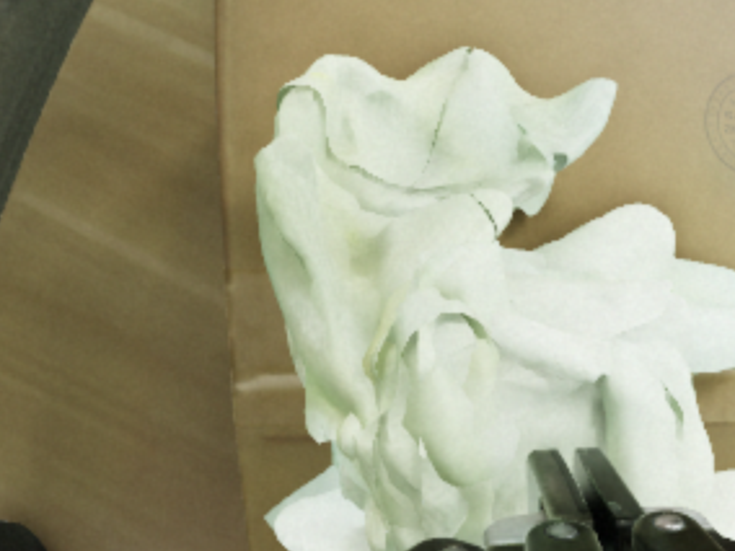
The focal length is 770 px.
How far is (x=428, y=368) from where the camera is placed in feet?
0.538

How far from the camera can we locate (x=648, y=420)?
0.169m

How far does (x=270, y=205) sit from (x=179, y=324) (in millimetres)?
418

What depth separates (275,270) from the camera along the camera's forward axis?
20.2cm

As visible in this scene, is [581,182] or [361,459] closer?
[361,459]

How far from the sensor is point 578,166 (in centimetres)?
30.5

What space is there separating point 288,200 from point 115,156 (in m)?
0.427

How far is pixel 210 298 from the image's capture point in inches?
23.21

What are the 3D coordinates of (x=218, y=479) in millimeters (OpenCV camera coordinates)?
(-123, 164, 606)

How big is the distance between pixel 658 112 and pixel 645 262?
0.066 metres

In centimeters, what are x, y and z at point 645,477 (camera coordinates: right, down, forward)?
(6.5, 4.7, 16.9)

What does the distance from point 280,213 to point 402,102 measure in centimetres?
8.7

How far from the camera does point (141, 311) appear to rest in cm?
59.5

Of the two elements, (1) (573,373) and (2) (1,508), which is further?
(2) (1,508)

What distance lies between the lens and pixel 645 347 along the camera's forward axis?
181mm

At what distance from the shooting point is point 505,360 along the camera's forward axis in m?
0.170
